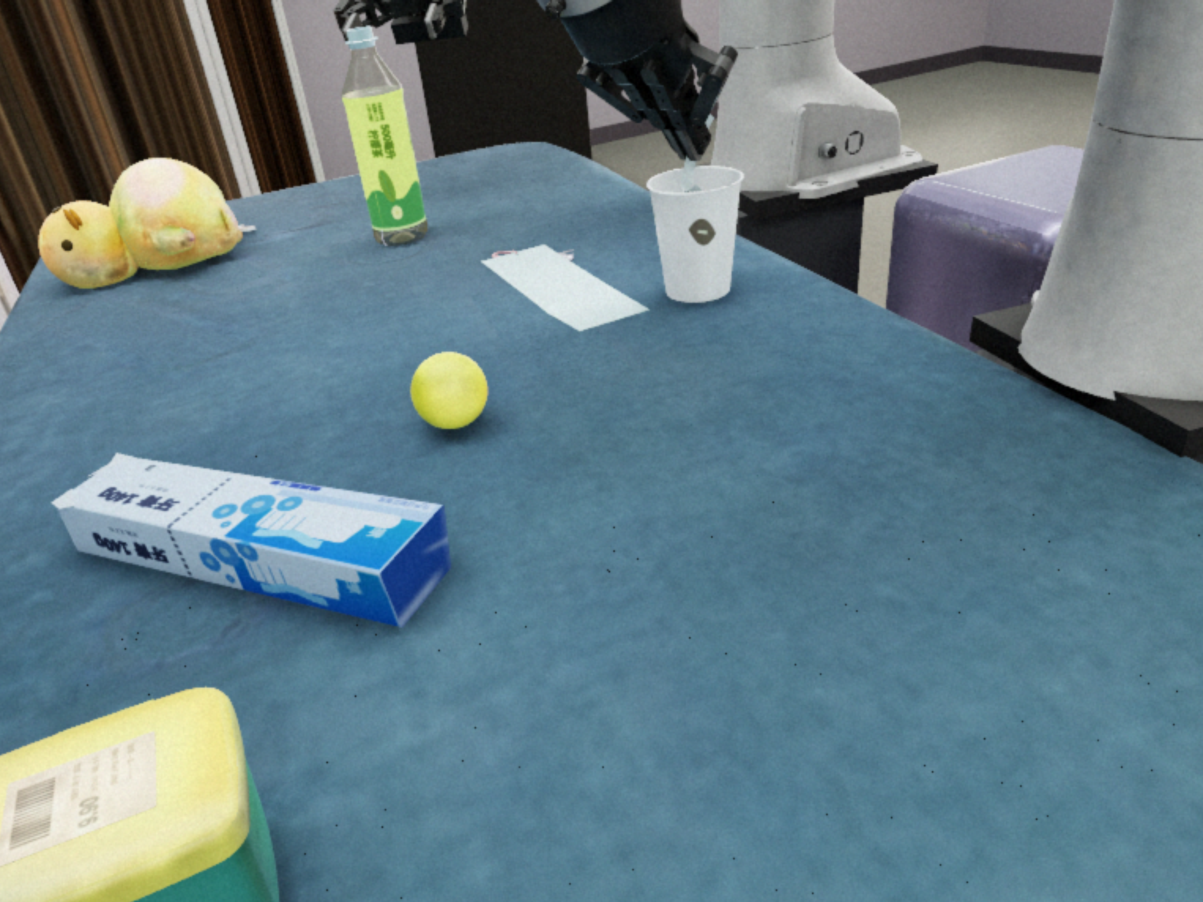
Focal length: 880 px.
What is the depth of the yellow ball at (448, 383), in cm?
57.9
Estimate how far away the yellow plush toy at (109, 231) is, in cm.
91.7
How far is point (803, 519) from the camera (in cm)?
46.0
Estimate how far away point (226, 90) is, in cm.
169.5
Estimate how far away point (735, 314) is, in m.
0.691
